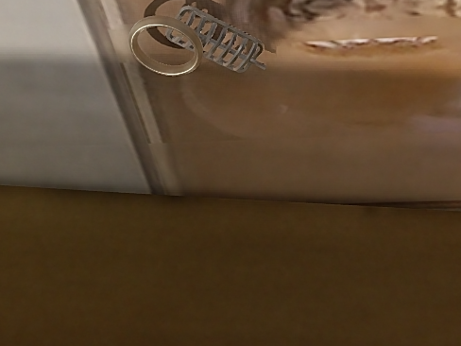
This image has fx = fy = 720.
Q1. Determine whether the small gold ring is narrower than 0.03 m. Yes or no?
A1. Yes.

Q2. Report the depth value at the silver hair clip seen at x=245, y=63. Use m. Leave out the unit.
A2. 0.130

